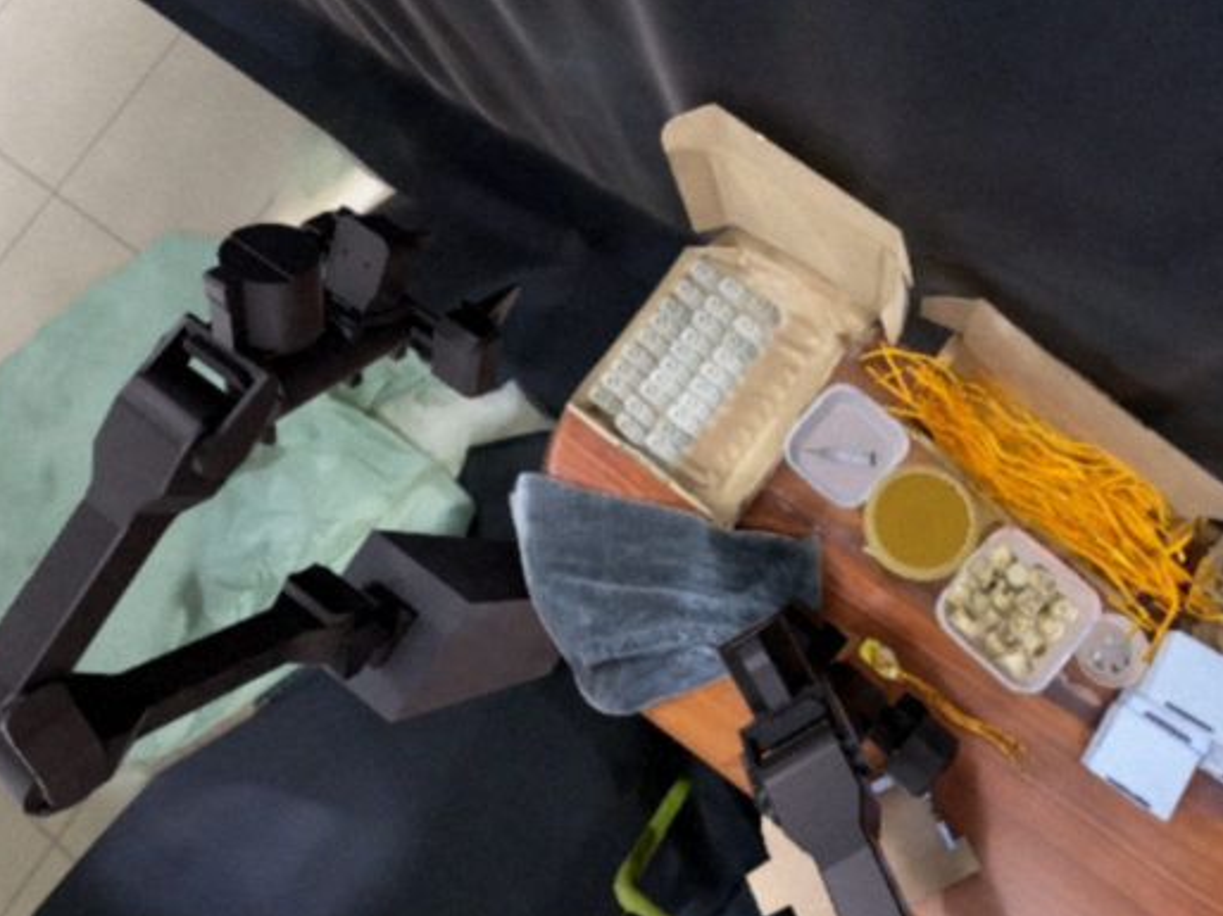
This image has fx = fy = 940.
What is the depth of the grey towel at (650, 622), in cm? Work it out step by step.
True size ≈ 20.0 cm
Edges: (630, 713), (676, 509)
Apparent size = √((676 - 630)² + (713 - 509)²) = 209 px
Depth = focal length · true size / apparent size = 940 · 20.0 / 209 = 90.0 cm
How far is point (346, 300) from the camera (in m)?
0.653
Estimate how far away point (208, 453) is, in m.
0.559
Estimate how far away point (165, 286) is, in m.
1.697
